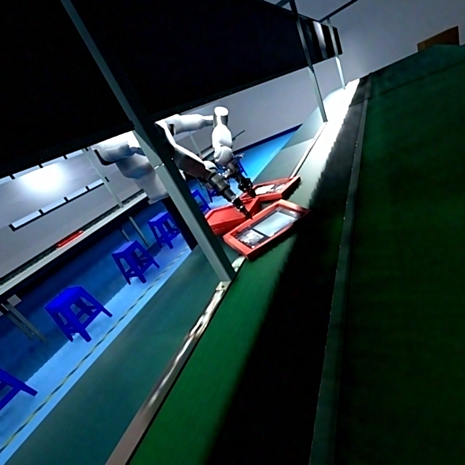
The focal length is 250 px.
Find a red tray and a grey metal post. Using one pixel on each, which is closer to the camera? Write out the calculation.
Red tray: at (292, 183), depth ≈ 135.9 cm
Grey metal post: at (218, 262), depth ≈ 83.5 cm
Comparison: 83.5 < 135.9
Answer: grey metal post
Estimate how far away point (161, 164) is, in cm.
69.7
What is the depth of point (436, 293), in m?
0.514
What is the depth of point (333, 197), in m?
1.099
